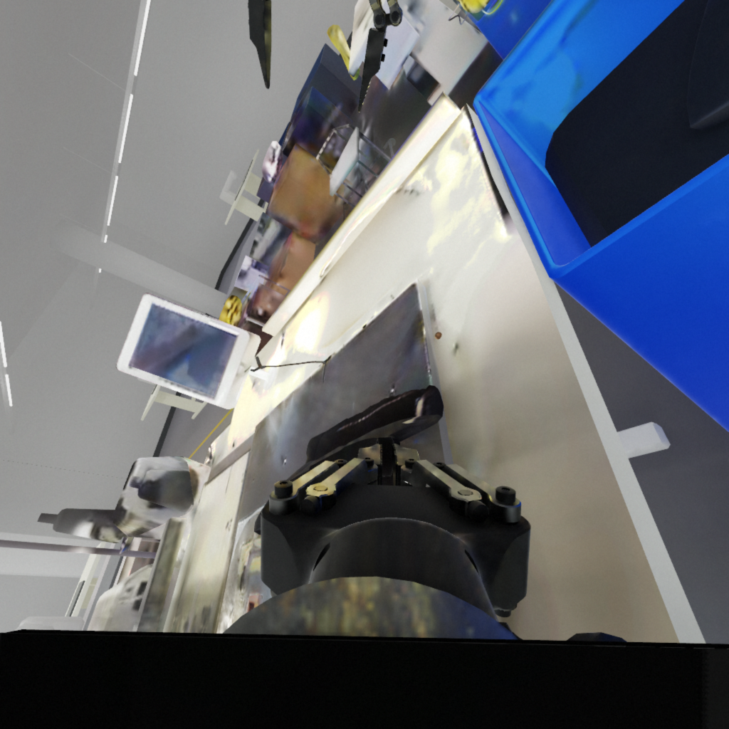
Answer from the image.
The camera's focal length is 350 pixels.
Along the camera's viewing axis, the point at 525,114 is 21.9 inches out.
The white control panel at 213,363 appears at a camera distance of 25.7 inches.
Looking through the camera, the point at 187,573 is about 28.2 inches away.
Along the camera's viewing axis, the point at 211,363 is 25.7 inches out.
